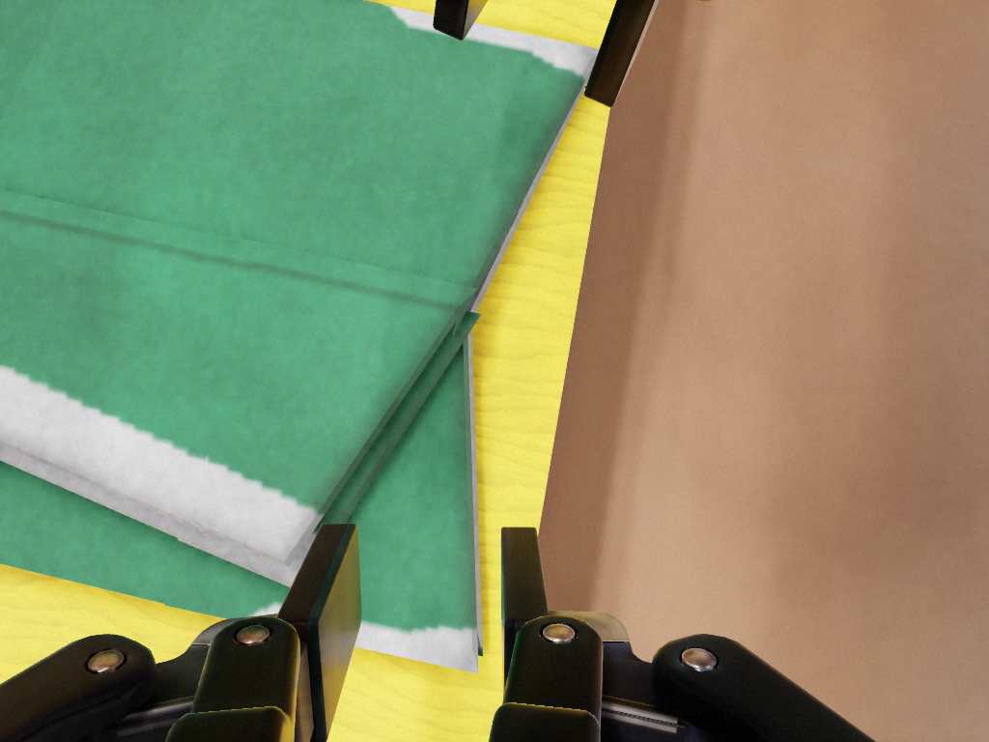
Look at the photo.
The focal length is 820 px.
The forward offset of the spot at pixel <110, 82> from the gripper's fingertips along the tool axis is 7.2 cm.
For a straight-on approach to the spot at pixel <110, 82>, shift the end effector 8.4 cm to the left and 9.9 cm up.
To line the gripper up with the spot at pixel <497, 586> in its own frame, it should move 1.4 cm to the right and 2.3 cm down.
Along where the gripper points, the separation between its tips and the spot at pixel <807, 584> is 10.3 cm.
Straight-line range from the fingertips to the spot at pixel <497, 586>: 4.6 cm.
